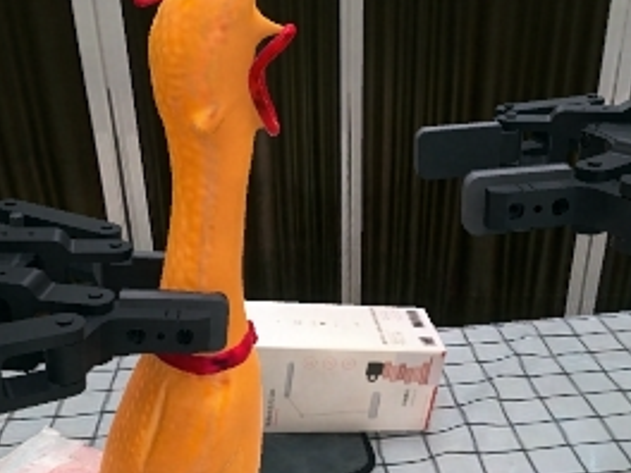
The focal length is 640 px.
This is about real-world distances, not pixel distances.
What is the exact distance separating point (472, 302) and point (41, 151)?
788mm

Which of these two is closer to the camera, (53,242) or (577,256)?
(53,242)

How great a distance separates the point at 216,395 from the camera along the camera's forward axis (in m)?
0.236

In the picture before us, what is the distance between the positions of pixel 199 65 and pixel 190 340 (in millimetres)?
94

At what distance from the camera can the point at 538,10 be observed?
95.2cm

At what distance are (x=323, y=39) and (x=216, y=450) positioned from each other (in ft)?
3.356

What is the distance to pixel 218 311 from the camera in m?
0.232

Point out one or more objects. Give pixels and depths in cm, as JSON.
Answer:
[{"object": "orange rubber chicken", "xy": [166, 416], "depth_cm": 23.8}]

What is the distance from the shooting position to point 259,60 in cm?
20.5

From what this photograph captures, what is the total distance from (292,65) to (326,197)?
28.4 centimetres

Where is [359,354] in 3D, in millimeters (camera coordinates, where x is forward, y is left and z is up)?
(596, -42, -110)

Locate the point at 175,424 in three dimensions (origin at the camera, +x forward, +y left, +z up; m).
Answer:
(0.236, 0.050, -0.068)

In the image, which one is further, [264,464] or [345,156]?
[345,156]

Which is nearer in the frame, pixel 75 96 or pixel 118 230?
pixel 118 230

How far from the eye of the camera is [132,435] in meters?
0.250

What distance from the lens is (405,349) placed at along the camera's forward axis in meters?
0.602

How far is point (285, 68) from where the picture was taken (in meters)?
1.105

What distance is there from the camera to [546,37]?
37.71 inches
